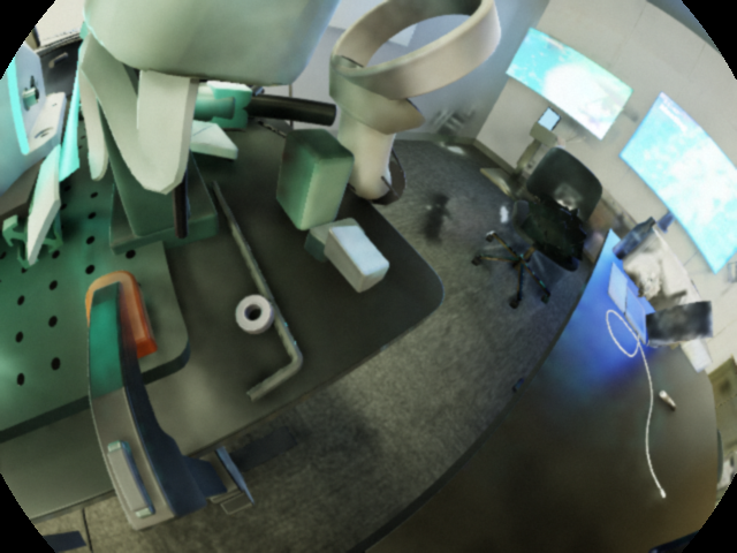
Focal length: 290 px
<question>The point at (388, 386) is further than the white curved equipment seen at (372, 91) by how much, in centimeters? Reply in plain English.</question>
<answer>The distance from the camera to the point at (388, 386) exceeds that to the white curved equipment seen at (372, 91) by 95.2 cm.</answer>
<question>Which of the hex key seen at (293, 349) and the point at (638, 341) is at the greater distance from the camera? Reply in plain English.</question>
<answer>Given the hex key seen at (293, 349) and the point at (638, 341), the farther one from the lens is the point at (638, 341).</answer>
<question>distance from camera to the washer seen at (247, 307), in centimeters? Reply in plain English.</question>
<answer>Seen from the camera, the washer seen at (247, 307) lies at a depth of 12.9 cm.</answer>
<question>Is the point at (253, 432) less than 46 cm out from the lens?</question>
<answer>Nope.</answer>
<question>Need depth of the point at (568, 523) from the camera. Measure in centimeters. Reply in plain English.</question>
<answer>The distance between the lens and the point at (568, 523) is 21.9 cm.</answer>
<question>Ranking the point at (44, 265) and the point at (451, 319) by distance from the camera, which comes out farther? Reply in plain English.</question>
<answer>Looking at the point at (44, 265) and the point at (451, 319), the one further back is the point at (451, 319).</answer>
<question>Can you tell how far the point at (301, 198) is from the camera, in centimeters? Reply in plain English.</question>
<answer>In camera coordinates, the point at (301, 198) has a depth of 15.8 cm.</answer>
